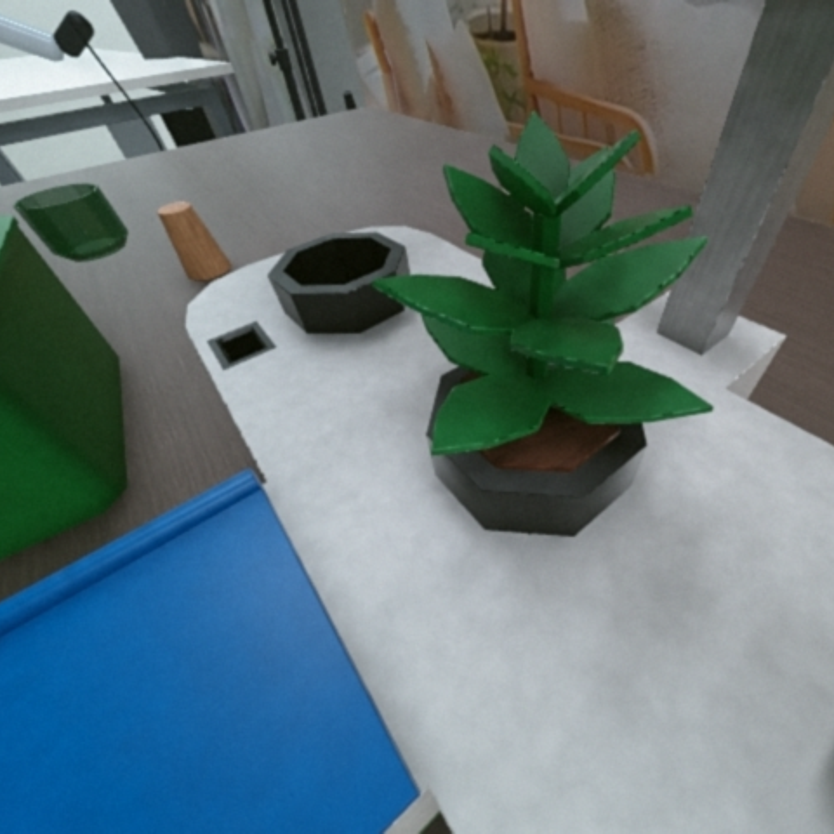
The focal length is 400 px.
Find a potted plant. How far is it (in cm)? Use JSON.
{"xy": [560, 414], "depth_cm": 8.6}
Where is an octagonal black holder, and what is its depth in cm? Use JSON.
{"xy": [344, 296], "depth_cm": 13.0}
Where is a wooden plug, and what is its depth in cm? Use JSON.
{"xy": [186, 228], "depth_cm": 28.8}
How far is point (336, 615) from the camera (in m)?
0.078
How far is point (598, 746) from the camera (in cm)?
6.3
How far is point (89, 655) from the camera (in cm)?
7.2
